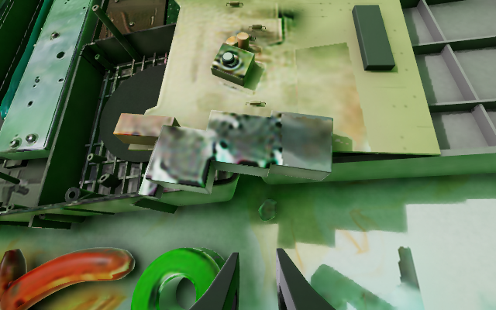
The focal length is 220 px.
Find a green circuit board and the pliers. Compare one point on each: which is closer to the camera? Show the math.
Green circuit board: at (226, 55), depth ~ 9.9 cm
Pliers: at (62, 272), depth ~ 13.2 cm
Depths: 9.9 < 13.2
Answer: green circuit board
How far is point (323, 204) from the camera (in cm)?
13.7
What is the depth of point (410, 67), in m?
0.105
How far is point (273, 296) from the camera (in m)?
0.123
